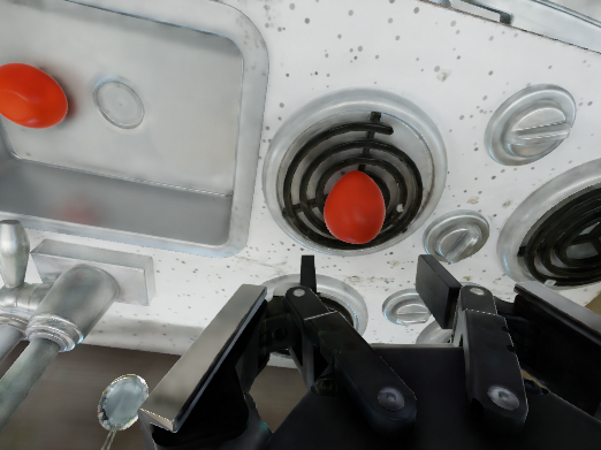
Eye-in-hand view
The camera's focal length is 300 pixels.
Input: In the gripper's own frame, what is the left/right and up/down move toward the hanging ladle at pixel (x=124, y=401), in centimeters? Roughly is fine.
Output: 19 left / 16 down
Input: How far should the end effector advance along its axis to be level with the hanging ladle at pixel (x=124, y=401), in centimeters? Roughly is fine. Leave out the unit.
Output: 5
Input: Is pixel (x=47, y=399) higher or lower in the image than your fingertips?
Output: Lower
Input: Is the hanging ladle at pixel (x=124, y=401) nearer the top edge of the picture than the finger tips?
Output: No
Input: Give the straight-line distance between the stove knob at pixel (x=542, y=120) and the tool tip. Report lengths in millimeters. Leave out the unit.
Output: 146
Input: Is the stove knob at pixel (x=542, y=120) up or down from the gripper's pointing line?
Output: up
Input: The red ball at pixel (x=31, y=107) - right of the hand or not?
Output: No
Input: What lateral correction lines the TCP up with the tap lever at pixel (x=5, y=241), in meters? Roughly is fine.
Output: 0.25 left
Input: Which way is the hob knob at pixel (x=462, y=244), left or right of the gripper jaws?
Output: right
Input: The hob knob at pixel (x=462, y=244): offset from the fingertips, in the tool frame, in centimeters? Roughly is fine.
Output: 9 right / 2 down / 7 forward
